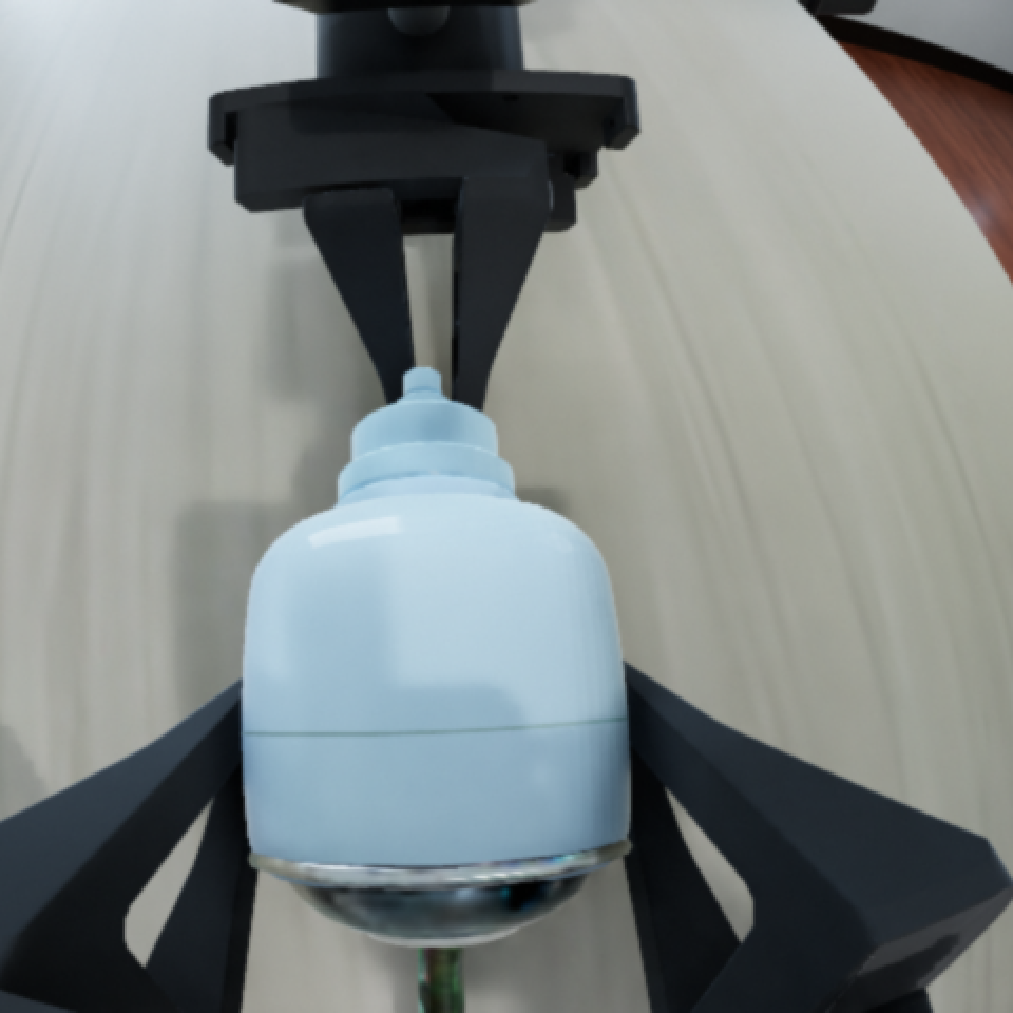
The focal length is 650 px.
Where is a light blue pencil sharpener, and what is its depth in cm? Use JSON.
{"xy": [385, 796], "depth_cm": 7.8}
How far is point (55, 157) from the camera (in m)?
0.251
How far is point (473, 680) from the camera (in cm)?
8.3
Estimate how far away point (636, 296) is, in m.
0.210
